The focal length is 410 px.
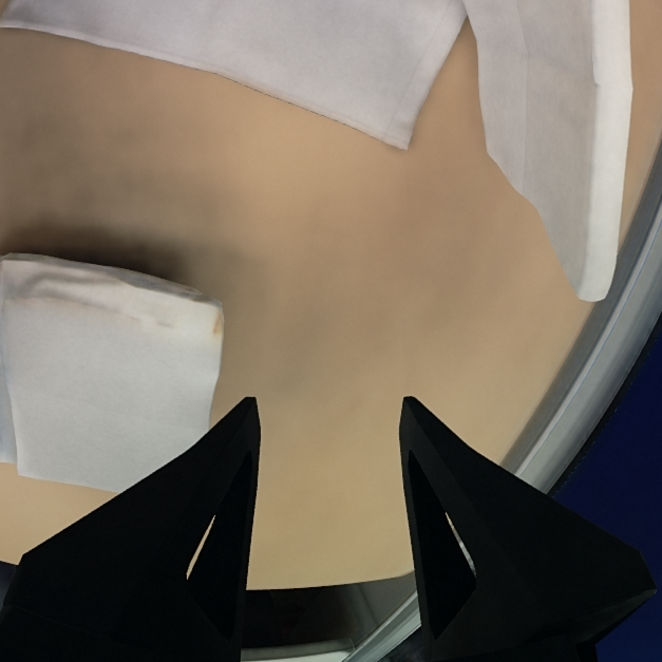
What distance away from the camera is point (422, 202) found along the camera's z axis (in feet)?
1.001

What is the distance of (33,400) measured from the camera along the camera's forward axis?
21.9 centimetres

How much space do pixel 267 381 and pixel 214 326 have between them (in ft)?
0.412

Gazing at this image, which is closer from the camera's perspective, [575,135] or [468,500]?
[468,500]

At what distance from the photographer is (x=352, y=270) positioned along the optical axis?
315 mm

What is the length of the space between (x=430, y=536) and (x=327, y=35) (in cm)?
28.2

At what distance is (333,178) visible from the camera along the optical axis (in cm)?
27.6

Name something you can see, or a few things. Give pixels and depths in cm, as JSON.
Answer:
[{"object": "folded towel", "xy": [68, 377], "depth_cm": 21.7}]

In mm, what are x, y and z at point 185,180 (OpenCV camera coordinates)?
(-97, -99, 245)

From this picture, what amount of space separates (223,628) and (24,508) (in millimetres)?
409

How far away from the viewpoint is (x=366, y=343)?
1.154ft

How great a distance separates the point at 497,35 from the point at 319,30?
4.97 inches

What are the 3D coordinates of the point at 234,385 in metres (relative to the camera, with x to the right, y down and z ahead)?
(-0.080, 0.046, 0.331)

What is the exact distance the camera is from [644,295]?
0.379 metres

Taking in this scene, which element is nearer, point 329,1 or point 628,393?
point 329,1

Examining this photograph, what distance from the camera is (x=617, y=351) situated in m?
0.406

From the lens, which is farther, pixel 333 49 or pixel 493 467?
pixel 333 49

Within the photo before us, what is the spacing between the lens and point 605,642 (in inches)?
12.27
